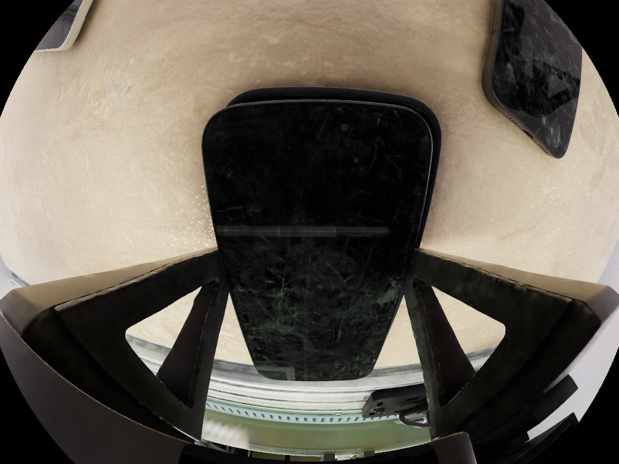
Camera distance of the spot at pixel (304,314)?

~9.1 centimeters

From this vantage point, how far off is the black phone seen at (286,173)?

~6.4 centimeters

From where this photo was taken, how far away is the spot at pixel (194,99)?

~7.2 centimeters

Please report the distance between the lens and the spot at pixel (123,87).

~6.6 centimeters

